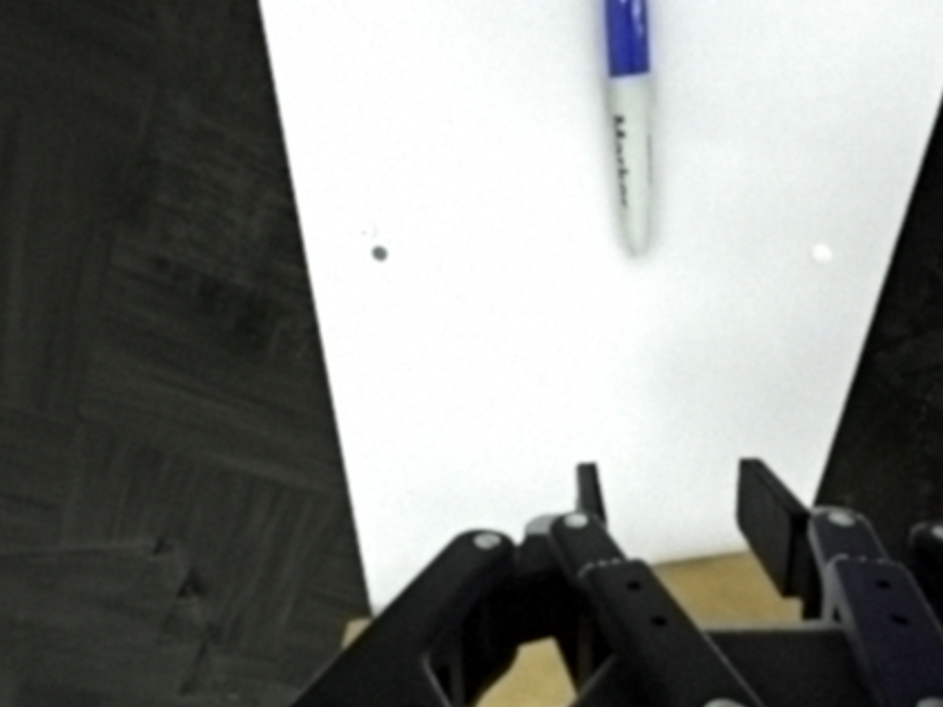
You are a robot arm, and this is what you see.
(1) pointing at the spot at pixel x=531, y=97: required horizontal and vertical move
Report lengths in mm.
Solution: left: 43, up: 132
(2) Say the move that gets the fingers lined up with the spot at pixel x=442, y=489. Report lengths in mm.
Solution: left: 100, down: 76
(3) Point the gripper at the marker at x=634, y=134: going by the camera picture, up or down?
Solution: up
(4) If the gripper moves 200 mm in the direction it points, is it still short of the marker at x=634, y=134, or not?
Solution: no
